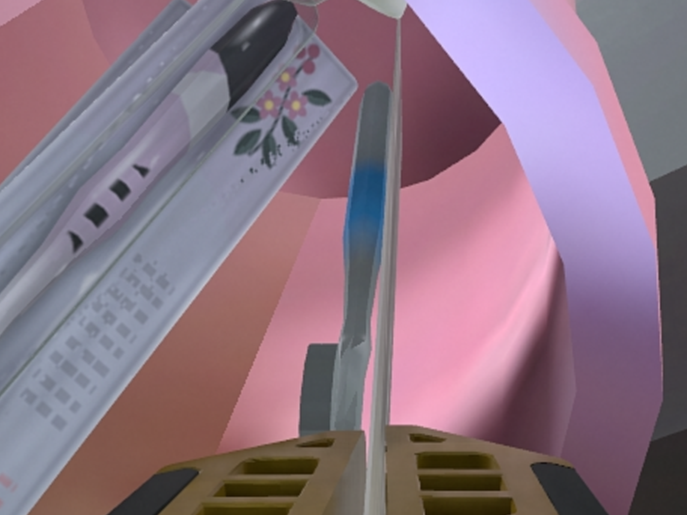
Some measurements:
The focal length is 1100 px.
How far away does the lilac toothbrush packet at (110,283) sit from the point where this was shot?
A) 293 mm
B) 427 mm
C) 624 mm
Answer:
A) 293 mm
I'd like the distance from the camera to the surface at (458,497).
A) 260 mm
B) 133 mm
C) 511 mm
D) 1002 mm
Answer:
B) 133 mm
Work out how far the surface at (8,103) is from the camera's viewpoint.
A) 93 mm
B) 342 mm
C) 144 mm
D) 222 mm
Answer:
B) 342 mm
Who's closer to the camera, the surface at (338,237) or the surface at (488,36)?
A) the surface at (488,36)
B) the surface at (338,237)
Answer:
A) the surface at (488,36)
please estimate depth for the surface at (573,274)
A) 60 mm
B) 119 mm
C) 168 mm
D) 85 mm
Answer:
C) 168 mm
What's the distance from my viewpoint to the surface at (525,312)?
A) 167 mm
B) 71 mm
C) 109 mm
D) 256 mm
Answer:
D) 256 mm
